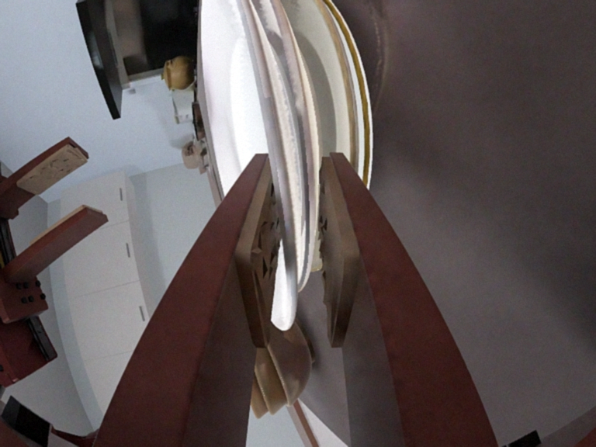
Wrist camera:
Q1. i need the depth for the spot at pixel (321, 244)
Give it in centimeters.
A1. 6.3 centimeters.

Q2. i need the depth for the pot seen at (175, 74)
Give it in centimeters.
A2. 114.0 centimeters.

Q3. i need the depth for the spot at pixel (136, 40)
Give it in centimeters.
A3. 98.5 centimeters.

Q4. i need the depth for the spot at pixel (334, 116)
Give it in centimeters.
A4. 10.2 centimeters.

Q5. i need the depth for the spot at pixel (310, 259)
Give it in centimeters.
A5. 8.3 centimeters.

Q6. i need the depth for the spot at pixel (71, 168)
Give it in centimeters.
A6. 10.1 centimeters.

